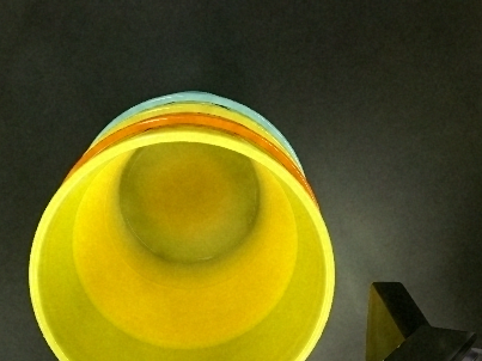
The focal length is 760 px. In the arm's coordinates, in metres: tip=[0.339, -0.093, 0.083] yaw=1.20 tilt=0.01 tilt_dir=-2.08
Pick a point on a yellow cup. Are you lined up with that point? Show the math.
Yellow cup: pixel (127, 271)
Spot straight below the gripper: (187, 199)
Offset right in the picture ≈ -0.020 m
Offset up in the picture ≈ -0.020 m
Picture right, in the arm's axes = (cos(yaw), sin(yaw)) = (cos(1.20), sin(1.20)) = (0.362, 0.932)
Picture up, in the arm's axes = (-sin(yaw), cos(yaw)) = (-0.932, 0.362)
Move = offset right × picture right + offset up × picture up = -0.020 × (0.362, 0.932) + (-0.020) × (-0.932, 0.362) = (0.011, -0.026) m
Target = tip + move = (0.339, -0.093) + (0.011, -0.026) = (0.350, -0.119) m
Length of the move = √(0.011² + (-0.026)²) = 0.028 m
Lined up (within 0.02 m)? 0.028 ≥ 0.02, so no
